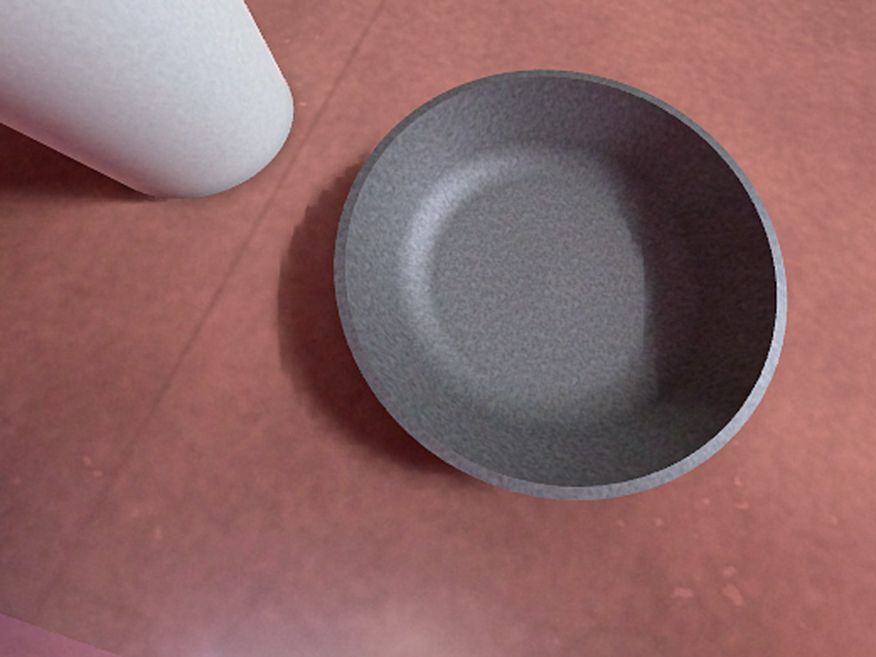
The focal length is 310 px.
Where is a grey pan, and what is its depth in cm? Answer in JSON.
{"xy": [560, 307], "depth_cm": 26.7}
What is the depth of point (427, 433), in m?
0.183
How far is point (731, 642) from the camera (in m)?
0.219
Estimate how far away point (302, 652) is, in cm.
20.6
